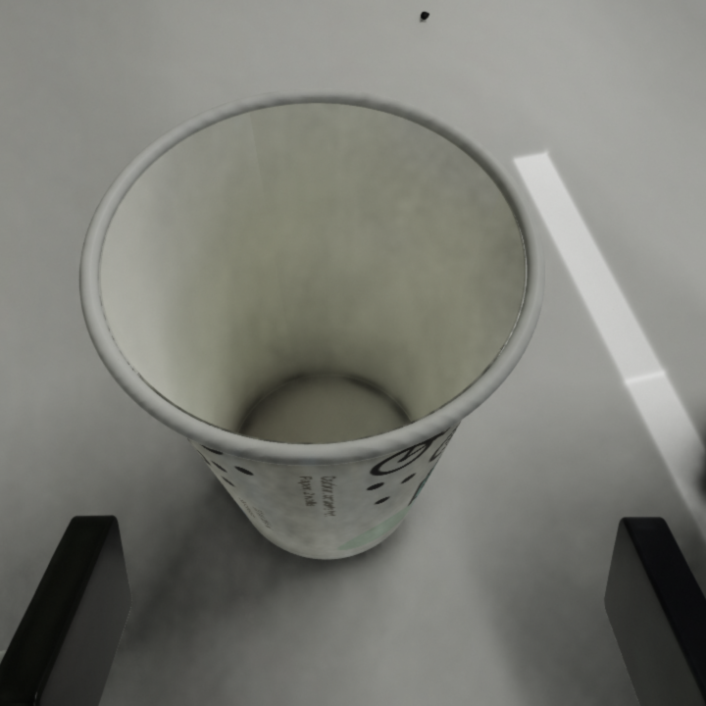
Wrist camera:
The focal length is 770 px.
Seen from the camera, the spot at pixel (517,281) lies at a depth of 15.2 cm.
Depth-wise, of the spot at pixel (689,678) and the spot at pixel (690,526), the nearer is the spot at pixel (689,678).
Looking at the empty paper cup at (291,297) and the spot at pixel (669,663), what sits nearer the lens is the spot at pixel (669,663).
